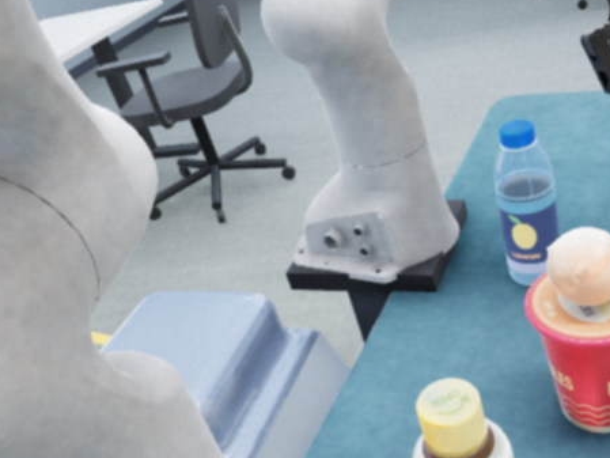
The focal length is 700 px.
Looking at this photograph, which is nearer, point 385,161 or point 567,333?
point 567,333

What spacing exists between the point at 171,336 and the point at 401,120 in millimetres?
379

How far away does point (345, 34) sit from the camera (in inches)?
26.02

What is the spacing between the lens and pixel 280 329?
0.902 metres

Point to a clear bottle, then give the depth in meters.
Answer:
(512, 173), 0.717 meters

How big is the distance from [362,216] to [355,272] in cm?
7.5

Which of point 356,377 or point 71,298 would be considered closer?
point 71,298

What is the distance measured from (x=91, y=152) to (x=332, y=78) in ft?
1.293

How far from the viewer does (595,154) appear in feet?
3.253

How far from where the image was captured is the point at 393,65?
740 millimetres

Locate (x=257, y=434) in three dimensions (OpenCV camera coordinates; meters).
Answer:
(-0.052, 0.230, 0.796)

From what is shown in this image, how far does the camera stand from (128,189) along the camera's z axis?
41.1 cm

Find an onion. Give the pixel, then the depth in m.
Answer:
(583, 268), 0.514 m

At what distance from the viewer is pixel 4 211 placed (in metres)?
0.341

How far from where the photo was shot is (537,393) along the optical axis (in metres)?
0.654

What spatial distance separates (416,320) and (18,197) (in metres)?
0.536

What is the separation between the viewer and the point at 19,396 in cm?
32.2

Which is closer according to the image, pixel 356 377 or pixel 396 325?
pixel 356 377

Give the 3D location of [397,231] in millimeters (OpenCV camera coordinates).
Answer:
(111, 3, 828)
